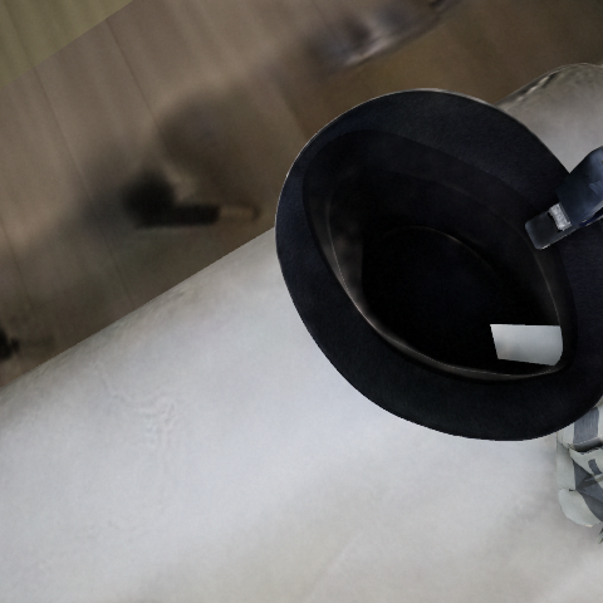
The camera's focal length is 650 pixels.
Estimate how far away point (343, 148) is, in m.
0.48
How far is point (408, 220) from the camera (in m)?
0.56
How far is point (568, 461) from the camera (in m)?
0.48
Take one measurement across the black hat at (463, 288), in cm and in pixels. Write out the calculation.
Physical size ~ 26.8 cm
Edges: (342, 113), (561, 429)
Size in the image = sqrt((561 - 342)**2 + (429 - 113)**2) = 384 px
